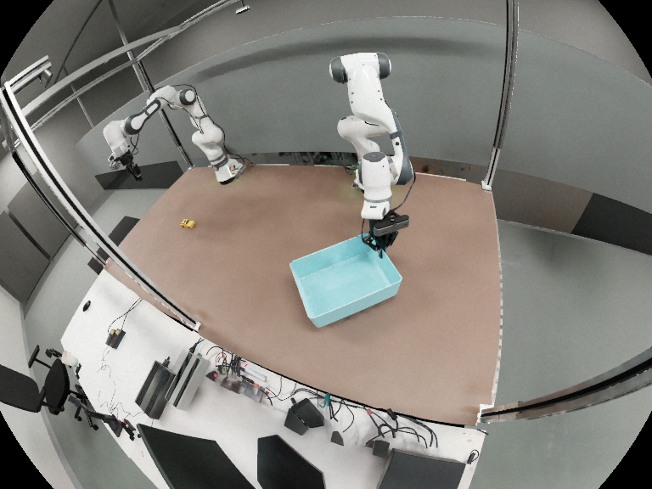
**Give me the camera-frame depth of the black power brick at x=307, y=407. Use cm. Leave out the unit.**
67.9

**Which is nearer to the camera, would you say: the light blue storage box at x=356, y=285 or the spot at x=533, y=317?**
light blue storage box at x=356, y=285

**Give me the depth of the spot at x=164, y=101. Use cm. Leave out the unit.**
101.9

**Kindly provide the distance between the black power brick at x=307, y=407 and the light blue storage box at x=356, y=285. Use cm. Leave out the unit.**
45.5

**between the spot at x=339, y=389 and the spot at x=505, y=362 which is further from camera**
spot at x=505, y=362

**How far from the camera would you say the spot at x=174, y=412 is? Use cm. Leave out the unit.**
71.5

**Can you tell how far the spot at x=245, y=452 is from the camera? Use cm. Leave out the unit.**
60.9

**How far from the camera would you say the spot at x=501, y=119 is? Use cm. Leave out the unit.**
86.2

